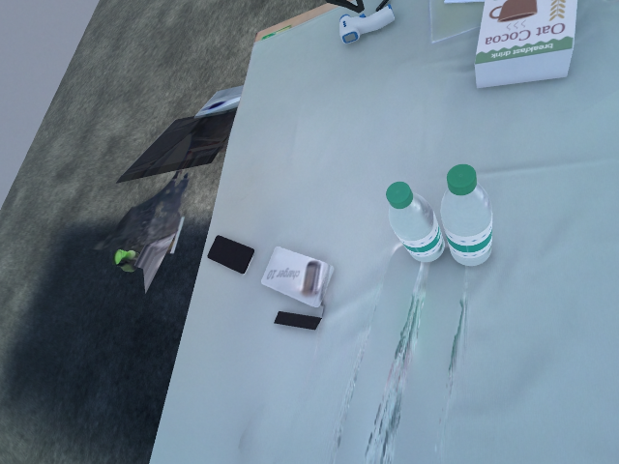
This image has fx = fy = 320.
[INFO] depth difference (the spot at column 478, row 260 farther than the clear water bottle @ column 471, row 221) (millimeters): 108
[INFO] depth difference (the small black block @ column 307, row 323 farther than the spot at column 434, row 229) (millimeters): 167
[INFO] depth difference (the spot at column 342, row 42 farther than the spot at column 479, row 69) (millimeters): 258
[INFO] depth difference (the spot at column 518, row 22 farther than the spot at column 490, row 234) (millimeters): 112
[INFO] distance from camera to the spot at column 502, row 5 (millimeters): 596
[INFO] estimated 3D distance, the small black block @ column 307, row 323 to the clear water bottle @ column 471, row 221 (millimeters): 365
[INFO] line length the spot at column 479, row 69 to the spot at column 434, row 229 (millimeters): 348
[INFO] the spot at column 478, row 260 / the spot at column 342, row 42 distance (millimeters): 668
